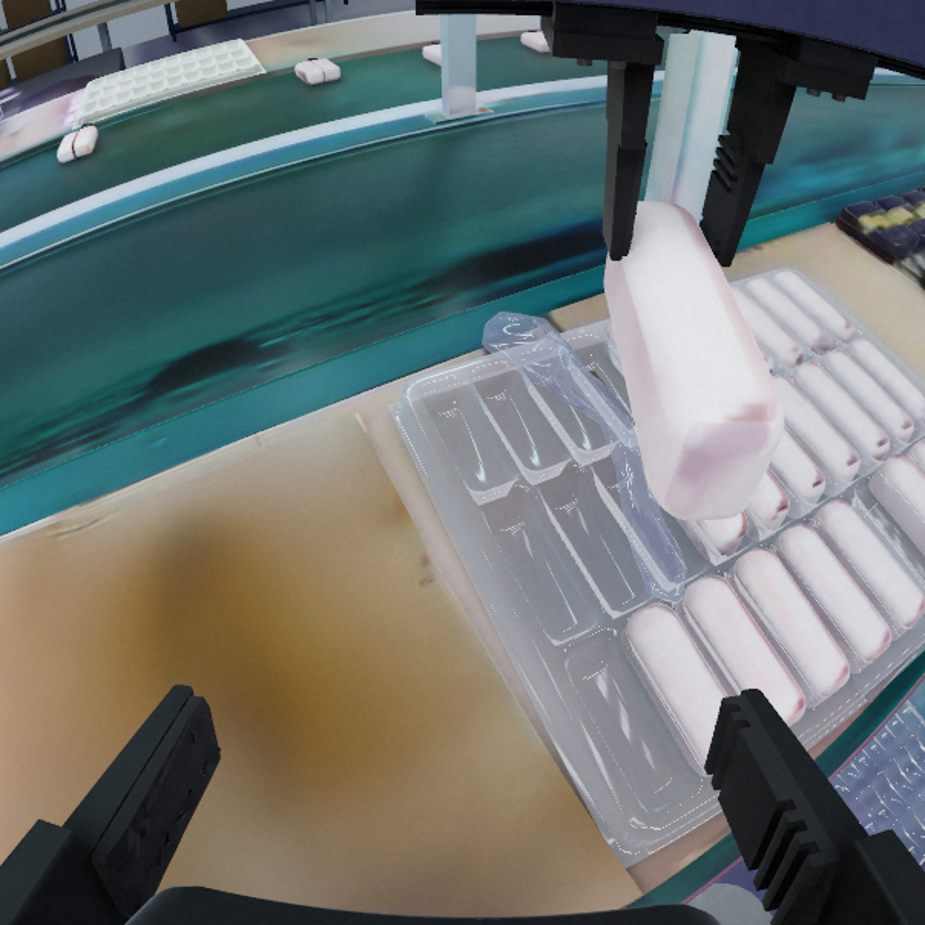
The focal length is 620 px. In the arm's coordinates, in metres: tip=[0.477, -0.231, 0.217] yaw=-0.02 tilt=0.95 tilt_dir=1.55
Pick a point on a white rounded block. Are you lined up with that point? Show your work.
White rounded block: at (677, 335)
Going straight down, the gripper lands at: (471, 834)
Offset right in the picture ≈ 0.051 m
Offset up in the picture ≈ 0.091 m
Picture right, in the arm's axes = (cos(yaw), sin(yaw)) = (cos(-0.02), sin(-0.02)) = (1.000, -0.020)
Picture up, in the arm's axes = (-sin(yaw), cos(yaw)) = (0.020, 1.000)
Move = offset right × picture right + offset up × picture up = 0.051 × (1.000, -0.020) + 0.091 × (0.020, 1.000) = (0.053, 0.090) m
New position = tip + move = (0.477, -0.231) + (0.053, 0.090) = (0.530, -0.141) m
Distance to move = √(0.053² + 0.090²) = 0.104 m
Lined up (within 0.02 m)? 0.104 ≥ 0.02, so no
